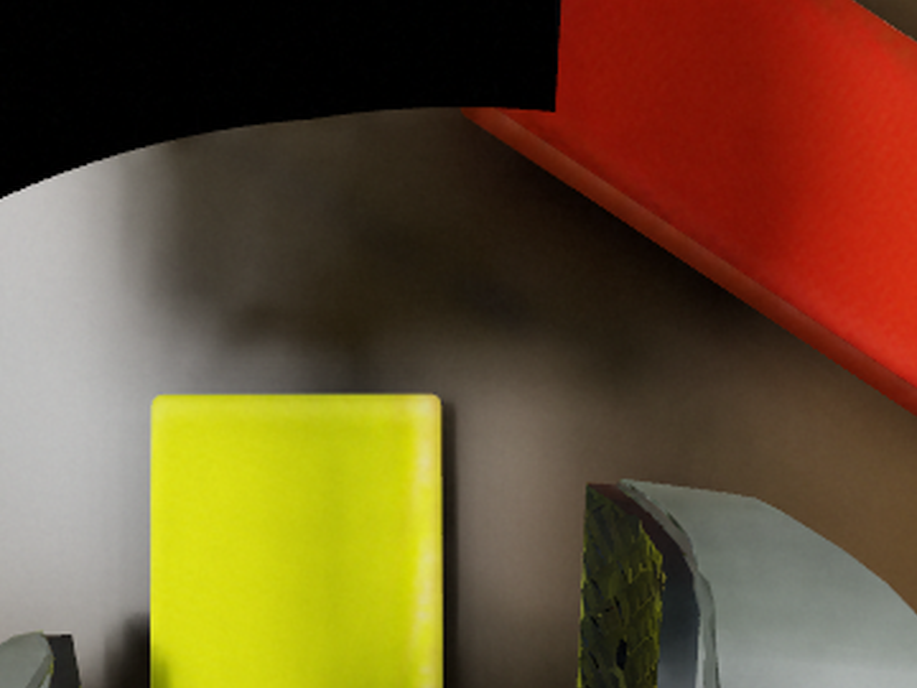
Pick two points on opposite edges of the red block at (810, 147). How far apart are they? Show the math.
Actual size ~ 3.0 cm
Opposite edges: (720, 285), (891, 25)
Size in the image = sqrt((891 - 720)**2 + (285 - 25)**2) = 311 px
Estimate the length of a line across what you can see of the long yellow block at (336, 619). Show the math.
Actual size ~ 2.8 cm
Opposite edges: (150, 619), (442, 619)
Size in the image = 442 - 150 = 292 px
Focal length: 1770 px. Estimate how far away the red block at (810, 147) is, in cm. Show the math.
Depth = focal length * actual size / size in the image = 1770 * 3.0 / 311 = 17.1 cm
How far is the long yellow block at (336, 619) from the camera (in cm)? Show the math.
Depth = focal length * actual size / size in the image = 1770 * 2.8 / 292 = 17.0 cm
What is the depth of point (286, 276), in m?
0.186
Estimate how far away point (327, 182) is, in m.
0.187
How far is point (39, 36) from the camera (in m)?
0.018
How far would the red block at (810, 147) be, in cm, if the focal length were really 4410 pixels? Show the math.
Depth = focal length * actual size / size in the image = 4410 * 3.0 / 311 = 42.5 cm
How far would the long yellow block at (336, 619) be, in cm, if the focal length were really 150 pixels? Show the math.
Depth = focal length * actual size / size in the image = 150 * 2.8 / 292 = 1.4 cm
